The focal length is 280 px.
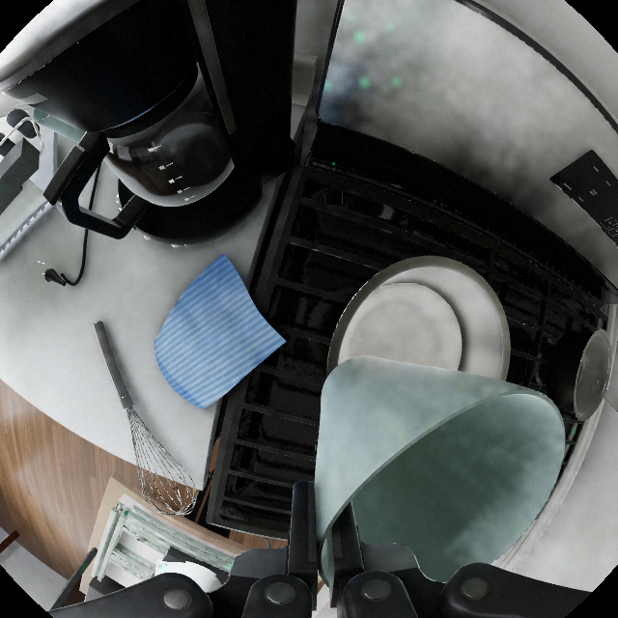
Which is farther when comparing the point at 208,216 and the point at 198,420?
the point at 198,420

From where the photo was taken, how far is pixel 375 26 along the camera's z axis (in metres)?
0.12

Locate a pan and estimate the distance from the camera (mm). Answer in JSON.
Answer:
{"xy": [479, 351], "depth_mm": 268}

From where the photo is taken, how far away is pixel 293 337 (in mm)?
376

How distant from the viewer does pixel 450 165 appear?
0.780ft

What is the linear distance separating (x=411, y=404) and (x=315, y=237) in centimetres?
33.5

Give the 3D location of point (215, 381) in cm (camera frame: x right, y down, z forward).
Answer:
(-11.0, 8.6, 30.6)

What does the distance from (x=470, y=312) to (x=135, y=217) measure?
0.39m

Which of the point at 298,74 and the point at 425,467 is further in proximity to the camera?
the point at 298,74

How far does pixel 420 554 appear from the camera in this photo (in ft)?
0.25

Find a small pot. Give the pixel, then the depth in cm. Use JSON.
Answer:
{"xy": [586, 377], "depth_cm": 33.0}

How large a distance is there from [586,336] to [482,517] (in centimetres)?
43.4

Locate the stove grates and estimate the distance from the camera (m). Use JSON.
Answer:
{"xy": [431, 215], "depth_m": 0.322}

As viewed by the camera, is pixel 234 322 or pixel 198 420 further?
pixel 198 420

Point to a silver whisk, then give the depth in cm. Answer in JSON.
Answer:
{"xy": [111, 368], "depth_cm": 30.3}

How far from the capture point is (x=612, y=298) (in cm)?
34.7

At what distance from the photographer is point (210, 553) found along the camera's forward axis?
44.6cm

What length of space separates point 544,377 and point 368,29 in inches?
23.09

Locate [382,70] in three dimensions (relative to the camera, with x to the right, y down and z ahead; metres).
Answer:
(0.059, -0.190, 0.156)

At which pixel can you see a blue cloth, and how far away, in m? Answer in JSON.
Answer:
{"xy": [227, 316], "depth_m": 0.311}

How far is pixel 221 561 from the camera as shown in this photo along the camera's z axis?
432mm

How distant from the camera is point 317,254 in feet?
1.24
